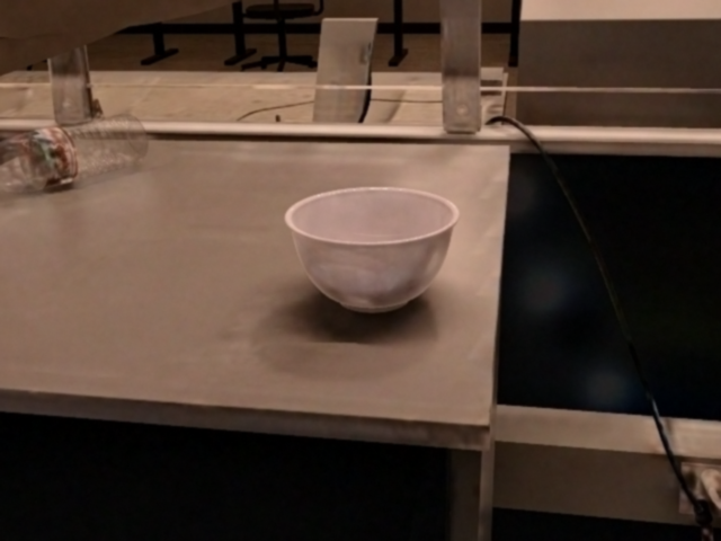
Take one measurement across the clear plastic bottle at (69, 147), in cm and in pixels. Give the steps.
Physical span ≈ 6.1 cm
Edges: (65, 125), (77, 180)
Span in the image = √((77 - 65)² + (180 - 125)²) = 56 px
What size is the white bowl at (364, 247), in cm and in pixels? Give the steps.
Physical span ≈ 10.7 cm
Edges: (296, 250), (447, 250)
Span in the image = 447 - 296 = 151 px
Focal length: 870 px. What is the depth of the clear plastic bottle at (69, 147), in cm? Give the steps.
Distance = focal length · physical span / span in the image = 870 · 6.1 / 56 = 94.8 cm
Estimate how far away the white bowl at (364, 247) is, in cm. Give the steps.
Distance = focal length · physical span / span in the image = 870 · 10.7 / 151 = 61.6 cm
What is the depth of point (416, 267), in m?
0.604
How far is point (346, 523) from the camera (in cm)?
80.9
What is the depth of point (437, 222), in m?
0.668
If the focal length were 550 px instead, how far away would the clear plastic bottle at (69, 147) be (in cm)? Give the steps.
Distance = focal length · physical span / span in the image = 550 · 6.1 / 56 = 59.9 cm
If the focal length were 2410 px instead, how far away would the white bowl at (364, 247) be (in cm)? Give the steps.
Distance = focal length · physical span / span in the image = 2410 · 10.7 / 151 = 170.8 cm
